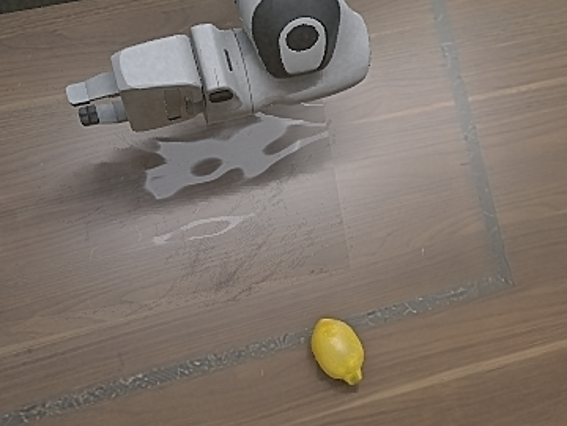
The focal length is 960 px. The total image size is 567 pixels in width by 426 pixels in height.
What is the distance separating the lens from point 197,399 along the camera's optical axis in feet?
3.864

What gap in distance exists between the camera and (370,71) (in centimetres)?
124.4

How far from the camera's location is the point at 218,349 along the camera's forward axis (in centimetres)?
118.7

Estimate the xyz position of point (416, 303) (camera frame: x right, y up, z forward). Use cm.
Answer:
(17.0, -11.6, 121.3)

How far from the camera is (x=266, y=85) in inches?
38.09

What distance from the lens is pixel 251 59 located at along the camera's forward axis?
956 mm

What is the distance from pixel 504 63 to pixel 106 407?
66.9 cm

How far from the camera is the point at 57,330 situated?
1175 millimetres

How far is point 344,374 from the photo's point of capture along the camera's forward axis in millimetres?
1148

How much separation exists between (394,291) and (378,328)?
0.052m

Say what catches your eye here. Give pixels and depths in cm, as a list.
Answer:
- yellow lemon [342, 363]: 114.0 cm

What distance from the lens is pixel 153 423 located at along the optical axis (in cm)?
117.1

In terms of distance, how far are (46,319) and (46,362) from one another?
0.050 metres

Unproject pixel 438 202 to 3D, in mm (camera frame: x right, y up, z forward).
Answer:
(201, 13, 1231)
